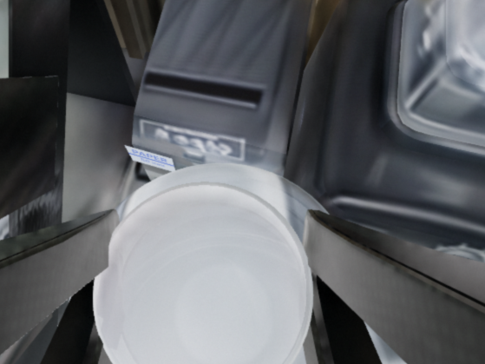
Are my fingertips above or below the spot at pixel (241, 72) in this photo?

below

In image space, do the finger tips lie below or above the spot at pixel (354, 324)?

above

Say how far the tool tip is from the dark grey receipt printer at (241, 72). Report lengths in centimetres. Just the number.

21.4

